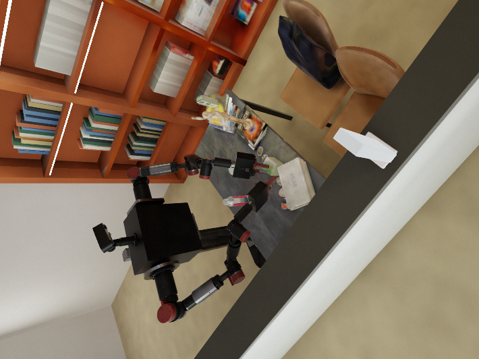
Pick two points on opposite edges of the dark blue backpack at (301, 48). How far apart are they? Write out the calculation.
Physical size ≈ 46.5 cm
Edges: (278, 28), (337, 81)
Size in the image = √((337 − 278)² + (81 − 28)²) = 79 px
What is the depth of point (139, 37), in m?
2.372
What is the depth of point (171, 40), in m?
2.545
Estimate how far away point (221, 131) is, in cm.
188.6
